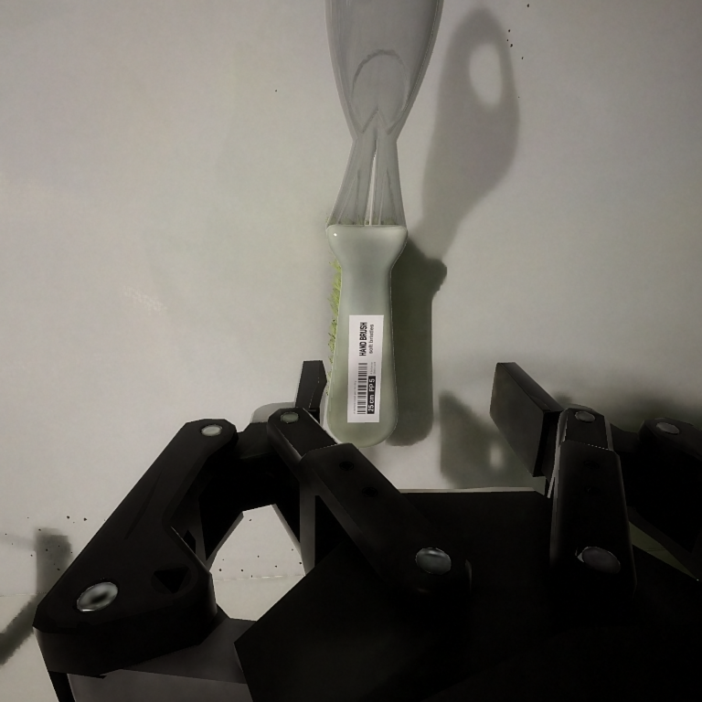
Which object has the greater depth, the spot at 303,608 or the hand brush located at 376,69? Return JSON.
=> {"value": "hand brush located at 376,69"}
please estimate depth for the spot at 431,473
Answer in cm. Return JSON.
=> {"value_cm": 32}
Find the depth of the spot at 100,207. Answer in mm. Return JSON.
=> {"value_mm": 253}
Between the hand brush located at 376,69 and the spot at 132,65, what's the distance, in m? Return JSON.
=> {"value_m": 0.14}
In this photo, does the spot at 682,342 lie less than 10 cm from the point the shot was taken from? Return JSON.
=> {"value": false}
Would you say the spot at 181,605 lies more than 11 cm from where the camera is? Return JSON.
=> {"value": false}
